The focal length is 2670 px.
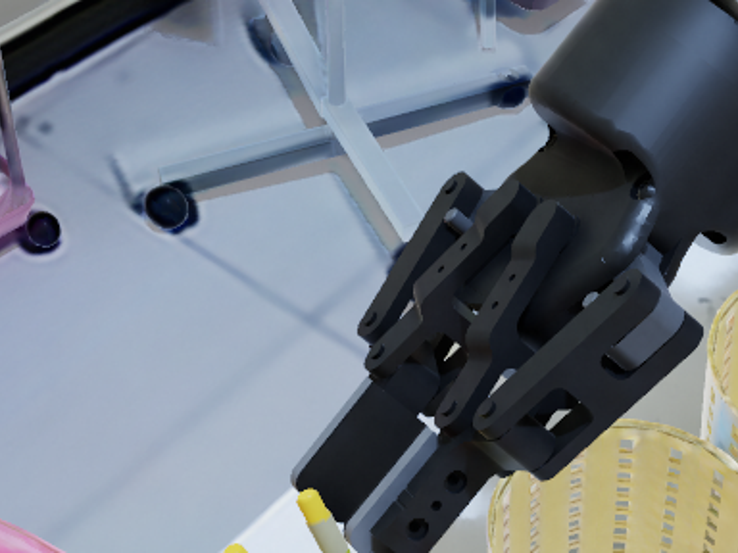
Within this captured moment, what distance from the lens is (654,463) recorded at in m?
0.826

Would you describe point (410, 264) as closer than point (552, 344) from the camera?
No

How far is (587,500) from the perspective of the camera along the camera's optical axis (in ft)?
2.758

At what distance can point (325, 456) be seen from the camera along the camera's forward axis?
29.39 inches

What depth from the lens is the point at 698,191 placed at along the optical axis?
0.700 metres

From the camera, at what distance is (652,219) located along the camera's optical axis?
2.287 feet

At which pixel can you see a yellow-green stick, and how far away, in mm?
[331,536], 735 mm

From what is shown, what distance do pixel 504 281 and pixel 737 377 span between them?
19.3 centimetres

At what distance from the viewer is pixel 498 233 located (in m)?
0.736

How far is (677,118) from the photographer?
697mm

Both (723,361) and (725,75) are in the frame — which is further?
(723,361)

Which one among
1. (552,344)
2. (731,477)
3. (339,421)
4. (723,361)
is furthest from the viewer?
(723,361)

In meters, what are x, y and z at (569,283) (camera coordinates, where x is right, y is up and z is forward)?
(0.053, -0.002, 0.701)

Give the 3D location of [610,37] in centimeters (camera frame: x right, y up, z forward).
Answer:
(6.4, 6.4, 71.0)

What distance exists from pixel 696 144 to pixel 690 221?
20mm

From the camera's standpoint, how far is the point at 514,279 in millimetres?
709
